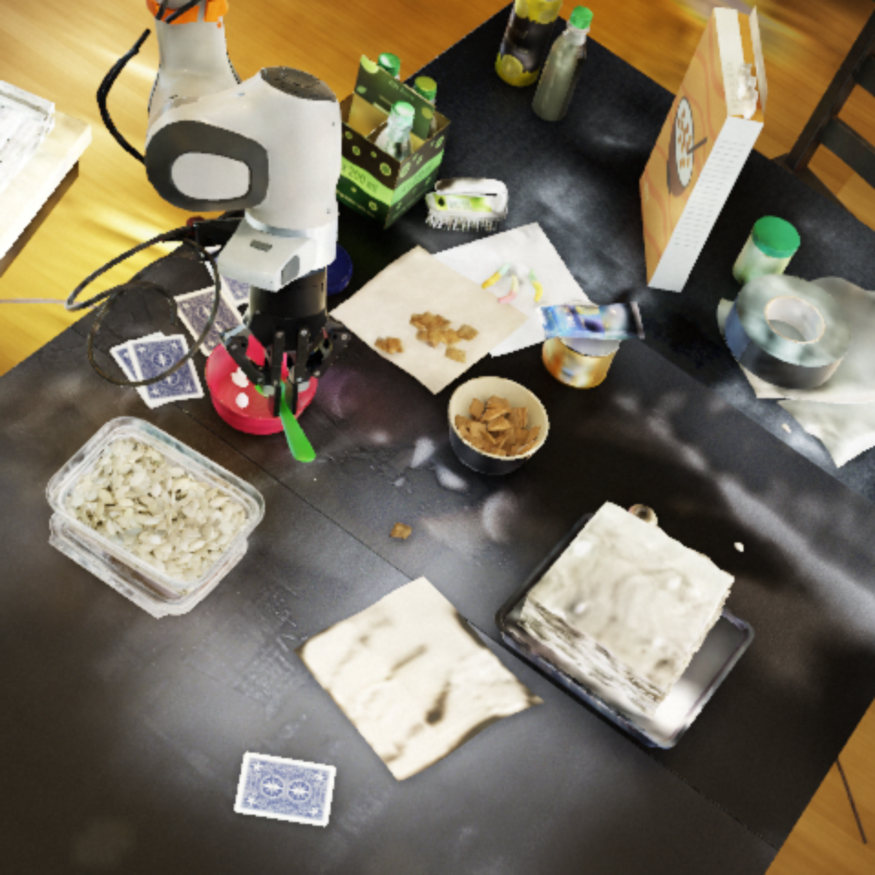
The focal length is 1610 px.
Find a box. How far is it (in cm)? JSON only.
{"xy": [720, 143], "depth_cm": 186.1}
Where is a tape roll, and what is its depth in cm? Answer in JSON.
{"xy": [757, 296], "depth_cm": 203.7}
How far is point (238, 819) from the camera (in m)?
1.512
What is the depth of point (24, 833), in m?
1.447
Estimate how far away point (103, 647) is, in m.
1.568
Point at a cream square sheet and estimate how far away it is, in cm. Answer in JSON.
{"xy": [379, 651], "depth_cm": 165.0}
